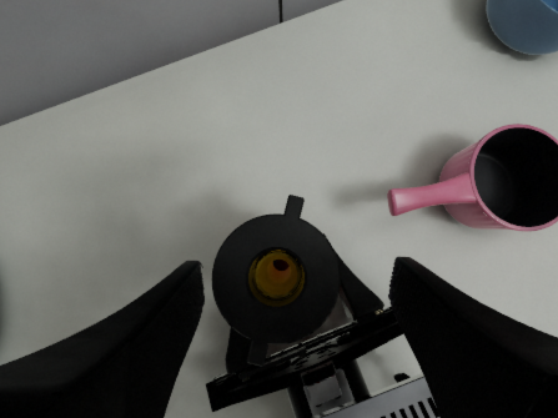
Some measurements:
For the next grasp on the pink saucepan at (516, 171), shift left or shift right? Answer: right
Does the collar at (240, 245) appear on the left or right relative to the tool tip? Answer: left
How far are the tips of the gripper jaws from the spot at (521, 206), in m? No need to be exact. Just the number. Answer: 0.26
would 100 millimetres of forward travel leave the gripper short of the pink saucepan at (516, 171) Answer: yes
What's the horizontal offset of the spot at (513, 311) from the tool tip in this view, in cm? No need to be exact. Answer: right: 21
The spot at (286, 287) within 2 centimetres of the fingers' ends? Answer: no
